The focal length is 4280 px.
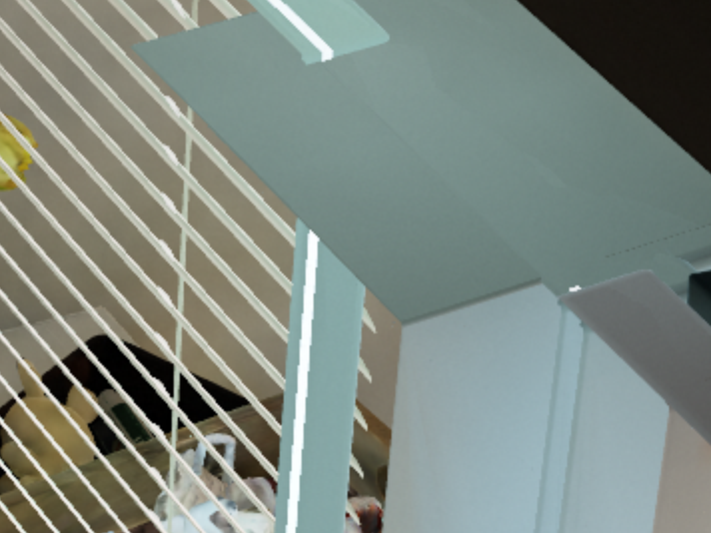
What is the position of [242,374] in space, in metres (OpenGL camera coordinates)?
(-0.072, -0.069, -2.743)

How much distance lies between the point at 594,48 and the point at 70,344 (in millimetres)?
1667

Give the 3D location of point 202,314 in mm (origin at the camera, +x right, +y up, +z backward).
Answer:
(-96, -30, -2693)

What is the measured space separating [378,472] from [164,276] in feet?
1.66

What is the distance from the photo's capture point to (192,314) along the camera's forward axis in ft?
8.82

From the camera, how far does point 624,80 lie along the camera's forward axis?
94.9 centimetres

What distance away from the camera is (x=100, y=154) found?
8.441ft

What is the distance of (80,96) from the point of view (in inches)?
100.00

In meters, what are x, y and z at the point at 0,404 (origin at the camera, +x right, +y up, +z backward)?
(-0.212, -0.082, -2.554)

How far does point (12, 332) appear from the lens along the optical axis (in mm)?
2613

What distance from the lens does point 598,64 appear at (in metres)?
0.95

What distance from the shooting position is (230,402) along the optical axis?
2.49m

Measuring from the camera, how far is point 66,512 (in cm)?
212.9

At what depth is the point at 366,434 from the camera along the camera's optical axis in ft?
7.13
